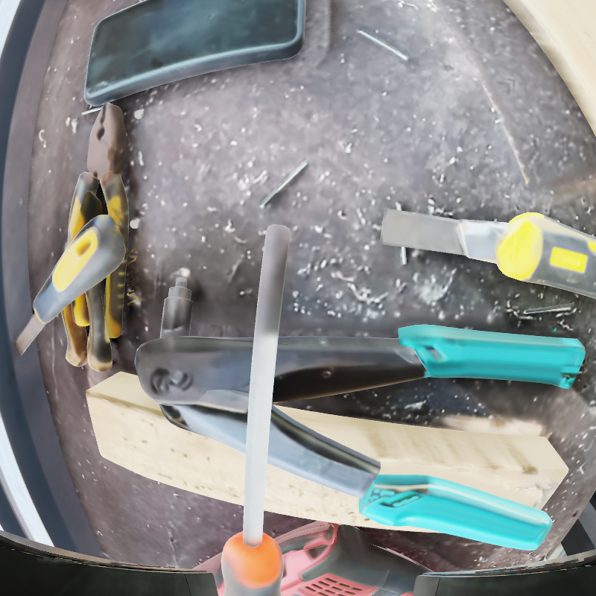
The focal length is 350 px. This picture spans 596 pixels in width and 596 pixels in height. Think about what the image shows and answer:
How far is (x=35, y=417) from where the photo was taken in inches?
10.33

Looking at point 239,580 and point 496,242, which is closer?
point 239,580

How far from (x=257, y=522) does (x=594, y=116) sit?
0.267 meters

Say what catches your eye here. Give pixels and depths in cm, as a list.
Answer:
- orange grey screwdriver (256,574): 7.8 cm

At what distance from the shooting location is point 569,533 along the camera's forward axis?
31.8cm

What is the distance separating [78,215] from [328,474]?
0.764 feet

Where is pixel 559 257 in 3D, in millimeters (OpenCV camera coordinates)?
(140, -25, 154)

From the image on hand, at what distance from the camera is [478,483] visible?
163 mm

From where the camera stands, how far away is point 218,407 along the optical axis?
0.177m

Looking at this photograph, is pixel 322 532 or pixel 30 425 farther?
pixel 30 425

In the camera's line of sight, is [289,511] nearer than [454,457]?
No

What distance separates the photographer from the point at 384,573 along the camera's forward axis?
19.0cm

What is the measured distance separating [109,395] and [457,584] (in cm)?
22.7

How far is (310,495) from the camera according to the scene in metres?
0.186

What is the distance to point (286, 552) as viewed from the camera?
201 mm

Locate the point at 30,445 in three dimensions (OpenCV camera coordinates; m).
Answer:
(-0.261, 0.132, 0.252)

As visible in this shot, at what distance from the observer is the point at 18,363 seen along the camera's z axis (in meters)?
0.248

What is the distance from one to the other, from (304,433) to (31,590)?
15.8 cm
